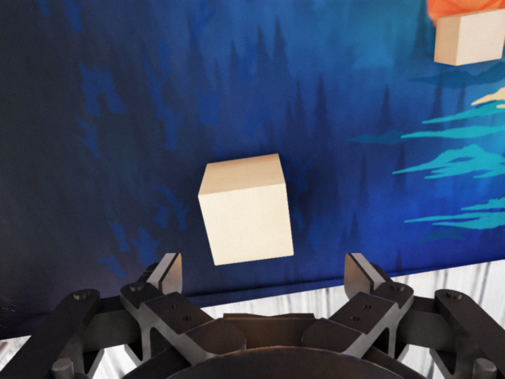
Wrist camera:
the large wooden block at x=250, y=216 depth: 23.5 centimetres.
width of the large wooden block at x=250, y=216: 6.0 centimetres.
